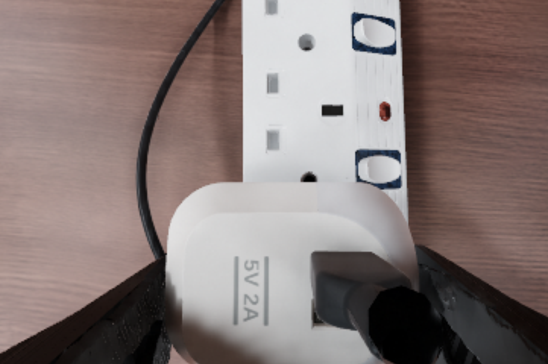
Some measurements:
TCP aim correction toward the white power strip at 339,44:
0.7 inches to the right / 2.4 inches up.
the white power strip at 339,44 forward separation from the jaw tips along the tool axis:
2.2 inches.
